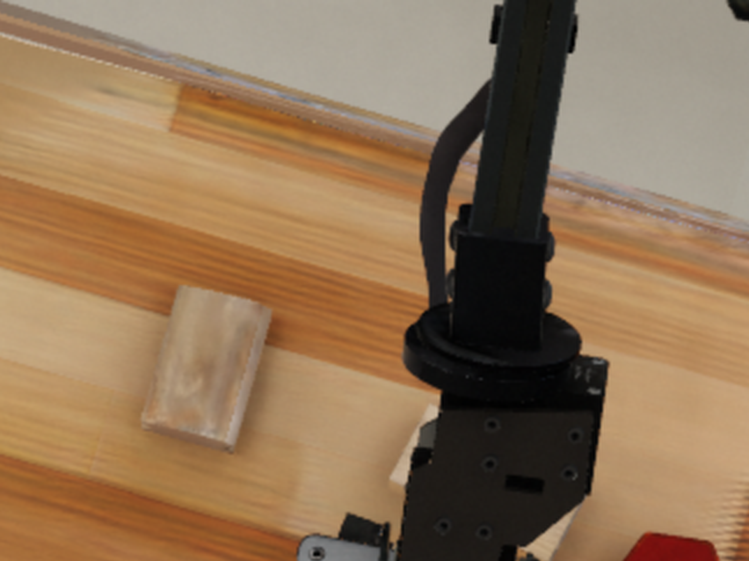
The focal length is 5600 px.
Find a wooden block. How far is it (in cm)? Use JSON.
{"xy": [216, 346], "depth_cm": 187.7}
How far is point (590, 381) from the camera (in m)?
1.604
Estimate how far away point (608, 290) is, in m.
1.915
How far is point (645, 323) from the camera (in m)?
1.914
